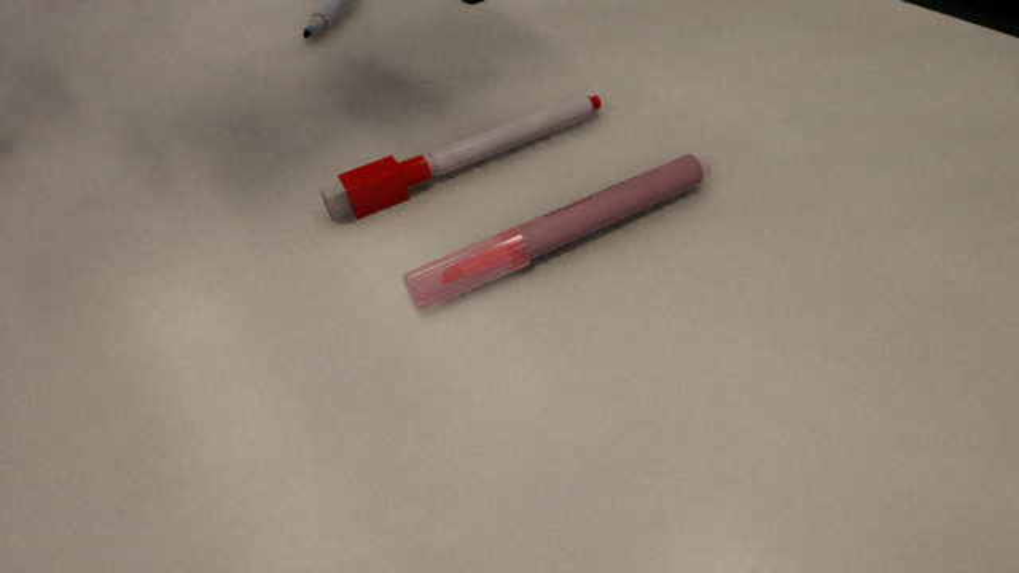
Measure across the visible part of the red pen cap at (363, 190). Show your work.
Real size ≈ 4.0 cm
Edge pixels: (324, 206), (427, 166)
Size in pixels = √((427 − 324)² + (206 − 166)²) = 110 px
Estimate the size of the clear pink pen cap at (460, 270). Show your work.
Real size ≈ 4.0 cm
Edge pixels: (407, 293), (525, 243)
Size in pixels = √((525 − 407)² + (293 − 243)²) = 128 px
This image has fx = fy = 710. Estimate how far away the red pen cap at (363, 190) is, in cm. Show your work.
Depth = focal length × real size ÷ size in pixels = 710 × 4.0 ÷ 110 = 25.8 cm
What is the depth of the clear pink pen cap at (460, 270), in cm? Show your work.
Depth = focal length × real size ÷ size in pixels = 710 × 4.0 ÷ 128 = 22.2 cm
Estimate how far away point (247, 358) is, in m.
0.220
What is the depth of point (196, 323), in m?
0.233
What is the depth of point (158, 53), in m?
0.378
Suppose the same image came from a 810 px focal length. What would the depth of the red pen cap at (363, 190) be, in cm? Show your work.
Depth = focal length × real size ÷ size in pixels = 810 × 4.0 ÷ 110 = 29.5 cm
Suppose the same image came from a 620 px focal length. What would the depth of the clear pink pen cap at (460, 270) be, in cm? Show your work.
Depth = focal length × real size ÷ size in pixels = 620 × 4.0 ÷ 128 = 19.4 cm
